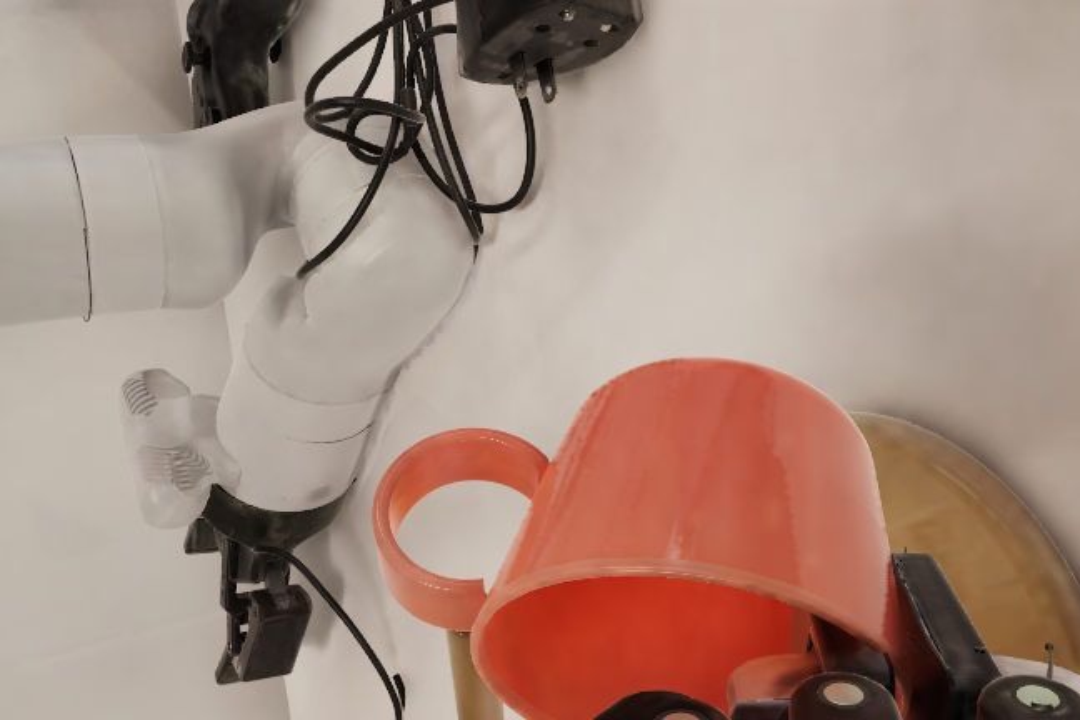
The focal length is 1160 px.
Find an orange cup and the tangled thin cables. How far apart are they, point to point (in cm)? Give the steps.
Orange cup: pixel (697, 569), depth ≈ 13.2 cm
Tangled thin cables: pixel (350, 102), depth ≈ 40.3 cm
Gap in the image plane ≈ 15.5 cm
Depth gap = 40.3 − 13.2 = 27.1 cm
Straight-line distance = √(gap in the image plane² + depth gap²) = √(15.5² + 27.1²) = 31.2 cm
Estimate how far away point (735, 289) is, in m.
0.38
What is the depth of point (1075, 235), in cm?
27.9
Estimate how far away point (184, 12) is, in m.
0.85
